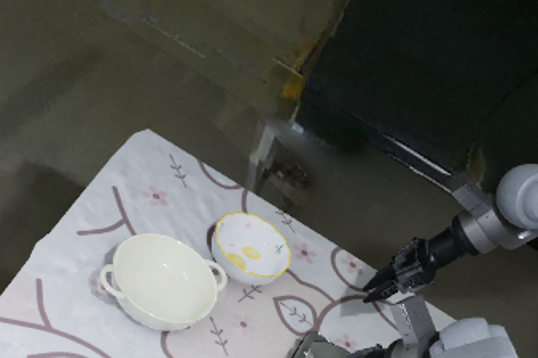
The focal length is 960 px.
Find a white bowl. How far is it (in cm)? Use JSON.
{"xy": [255, 247], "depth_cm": 169.9}
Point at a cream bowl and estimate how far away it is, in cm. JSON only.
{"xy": [152, 266], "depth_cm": 155.8}
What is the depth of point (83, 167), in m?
2.77
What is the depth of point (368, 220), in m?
3.20
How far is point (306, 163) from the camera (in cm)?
325.5
